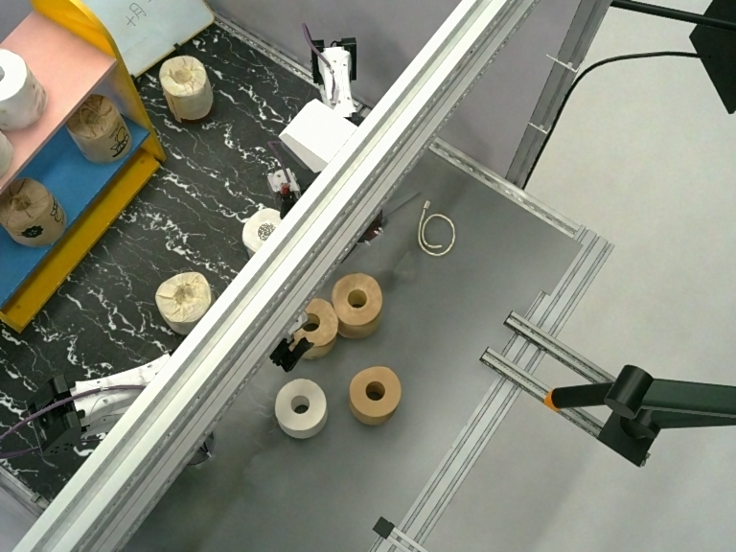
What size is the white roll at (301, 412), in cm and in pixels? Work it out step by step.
Physical size ≈ 12.6 cm
Endpoints: (301, 378), (301, 437)
Size in the image = 437 - 378 = 59 px
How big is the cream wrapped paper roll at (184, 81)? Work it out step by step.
Physical size ≈ 15.9 cm
Endpoints: (176, 56), (198, 123)
Size in the image = sqrt((198 - 176)^2 + (123 - 56)^2) = 71 px
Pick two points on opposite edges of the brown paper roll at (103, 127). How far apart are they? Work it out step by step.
Physical size ≈ 11.0 cm
Endpoints: (77, 145), (121, 116)
Size in the image = sqrt((121 - 77)^2 + (145 - 116)^2) = 53 px
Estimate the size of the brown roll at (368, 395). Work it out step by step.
Physical size ≈ 10.4 cm
Endpoints: (350, 395), (401, 395)
Size in the image = 401 - 350 = 51 px
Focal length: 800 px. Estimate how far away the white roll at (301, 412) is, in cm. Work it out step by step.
Depth = focal length * physical size / size in the image = 800 * 12.6 / 59 = 170.8 cm
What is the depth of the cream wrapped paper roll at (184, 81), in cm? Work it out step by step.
Depth = focal length * physical size / size in the image = 800 * 15.9 / 71 = 179.2 cm
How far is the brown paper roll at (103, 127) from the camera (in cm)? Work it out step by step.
Depth = focal length * physical size / size in the image = 800 * 11.0 / 53 = 166.0 cm
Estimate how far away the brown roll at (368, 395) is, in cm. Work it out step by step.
Depth = focal length * physical size / size in the image = 800 * 10.4 / 51 = 163.1 cm
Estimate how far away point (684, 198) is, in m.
2.748
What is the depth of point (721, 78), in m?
1.388
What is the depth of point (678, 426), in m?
1.531
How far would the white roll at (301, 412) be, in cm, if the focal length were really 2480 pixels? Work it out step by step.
Depth = focal length * physical size / size in the image = 2480 * 12.6 / 59 = 529.6 cm
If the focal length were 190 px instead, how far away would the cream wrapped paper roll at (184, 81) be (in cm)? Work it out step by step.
Depth = focal length * physical size / size in the image = 190 * 15.9 / 71 = 42.5 cm
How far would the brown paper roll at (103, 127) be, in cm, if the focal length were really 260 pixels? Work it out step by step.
Depth = focal length * physical size / size in the image = 260 * 11.0 / 53 = 54.0 cm
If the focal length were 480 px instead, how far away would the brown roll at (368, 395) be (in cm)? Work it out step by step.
Depth = focal length * physical size / size in the image = 480 * 10.4 / 51 = 97.9 cm
